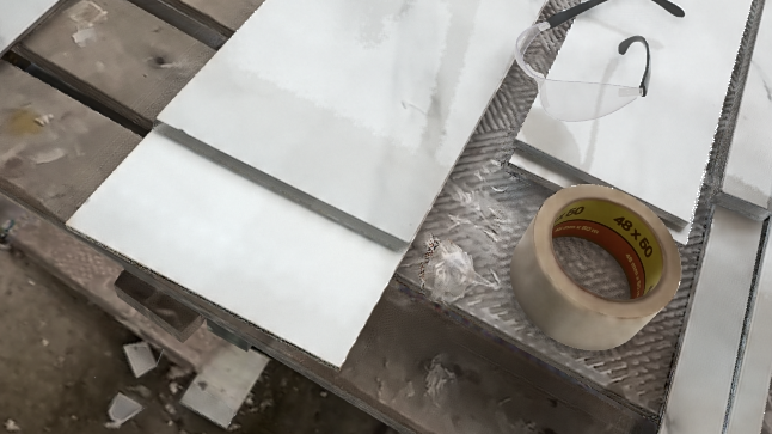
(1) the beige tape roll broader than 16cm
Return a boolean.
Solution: False
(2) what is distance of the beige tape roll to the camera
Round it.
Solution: Depth: 47cm.
